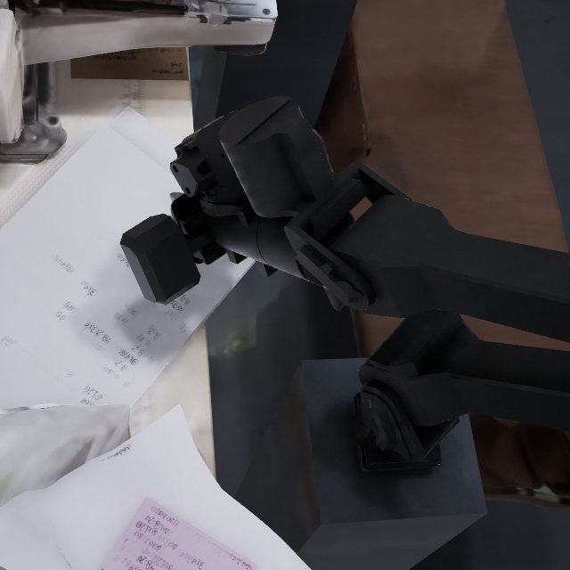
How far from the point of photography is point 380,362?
0.718 metres

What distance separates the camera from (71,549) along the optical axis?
0.728 metres

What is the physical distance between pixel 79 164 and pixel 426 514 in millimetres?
419

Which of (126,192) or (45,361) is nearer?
(45,361)

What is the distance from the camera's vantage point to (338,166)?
135.7 centimetres

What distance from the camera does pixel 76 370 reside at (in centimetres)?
83.0

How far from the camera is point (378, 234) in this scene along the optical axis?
0.657 meters

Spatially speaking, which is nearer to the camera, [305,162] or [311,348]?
[305,162]

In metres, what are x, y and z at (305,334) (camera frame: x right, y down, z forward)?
(0.035, 0.082, 1.707)

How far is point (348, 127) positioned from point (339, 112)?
43 millimetres

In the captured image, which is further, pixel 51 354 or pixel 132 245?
pixel 51 354

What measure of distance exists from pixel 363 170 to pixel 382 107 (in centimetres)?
68.2

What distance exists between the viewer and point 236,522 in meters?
0.776

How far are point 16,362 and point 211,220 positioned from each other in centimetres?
19.8

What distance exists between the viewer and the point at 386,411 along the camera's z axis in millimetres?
732

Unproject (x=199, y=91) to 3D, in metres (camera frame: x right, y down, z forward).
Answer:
(-0.126, -0.287, 1.523)

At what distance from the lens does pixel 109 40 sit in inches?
34.59

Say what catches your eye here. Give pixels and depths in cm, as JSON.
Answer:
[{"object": "white paper sheet", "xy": [90, 494], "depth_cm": 75.0}]
